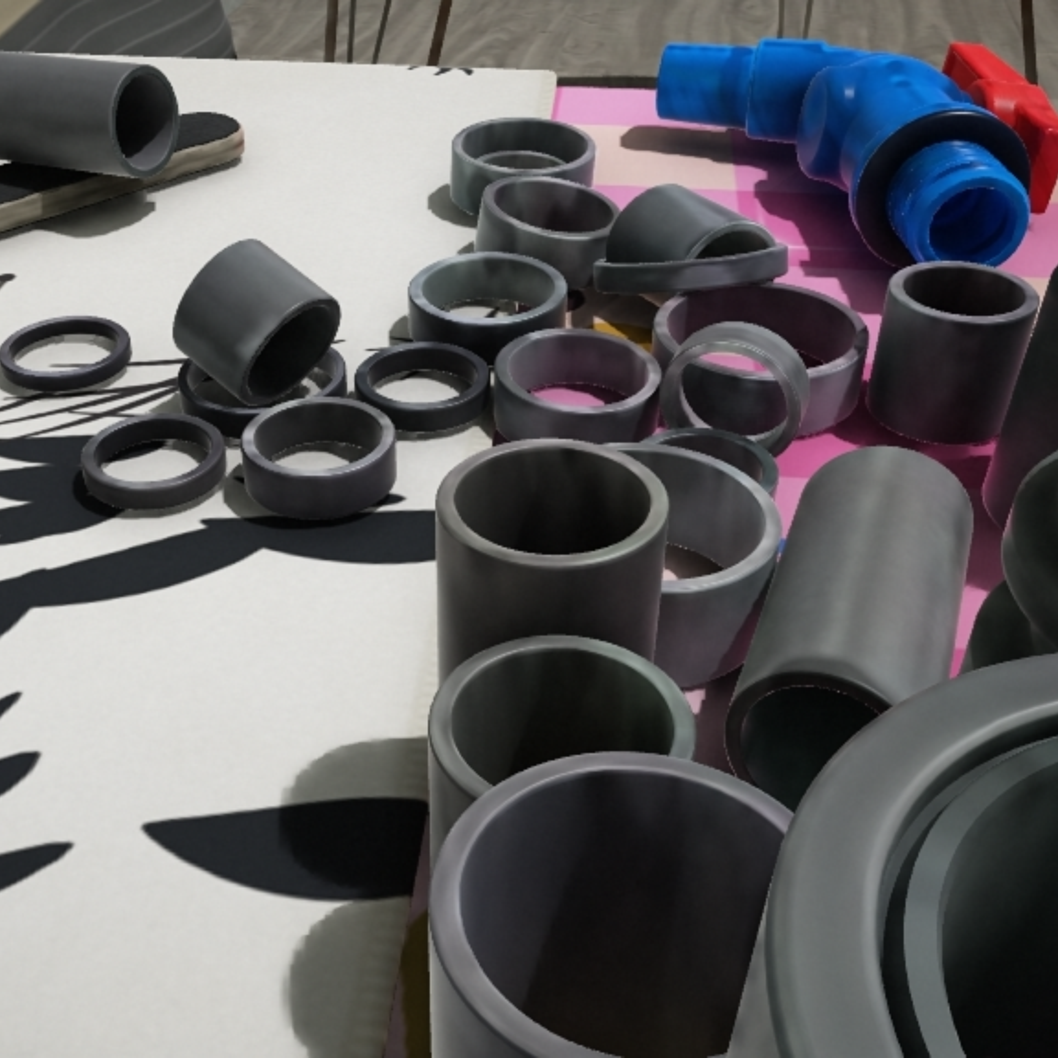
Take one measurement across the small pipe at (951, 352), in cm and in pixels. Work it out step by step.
Actual span ≈ 2.9 cm
Edges: (934, 442), (969, 262)
Apparent span = √((969 − 934)² + (442 − 262)²) = 183 px
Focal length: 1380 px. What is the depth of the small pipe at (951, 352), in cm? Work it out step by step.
Depth = focal length × actual span / apparent span = 1380 × 2.9 / 183 = 21.9 cm
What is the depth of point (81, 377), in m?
0.22
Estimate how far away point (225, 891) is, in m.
0.14
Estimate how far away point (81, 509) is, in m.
0.20
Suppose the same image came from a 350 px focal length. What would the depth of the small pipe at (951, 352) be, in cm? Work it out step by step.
Depth = focal length × actual span / apparent span = 350 × 2.9 / 183 = 5.5 cm
